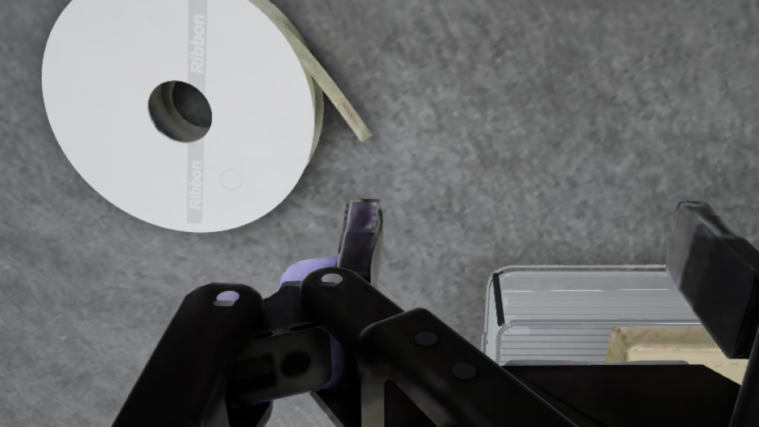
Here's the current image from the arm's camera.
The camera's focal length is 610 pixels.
Which is closer, pixel (631, 138) or the white ribbon spool @ (99, 95), to the gripper fingertips? Answer in a sentence. Pixel (631, 138) is the closer one.
What's the fingertip-to-target distance if the target is pixel (582, 147)? Measure in mm. Tell me briefly. 55 millimeters in a straight line.
